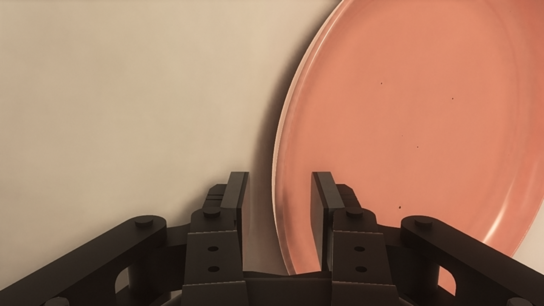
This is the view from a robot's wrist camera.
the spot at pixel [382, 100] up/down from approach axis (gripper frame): Up 2.5 cm
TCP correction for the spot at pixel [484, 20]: Right 10.9 cm, then up 6.1 cm
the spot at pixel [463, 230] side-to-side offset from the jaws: Right 11.2 cm
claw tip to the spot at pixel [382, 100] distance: 8.7 cm
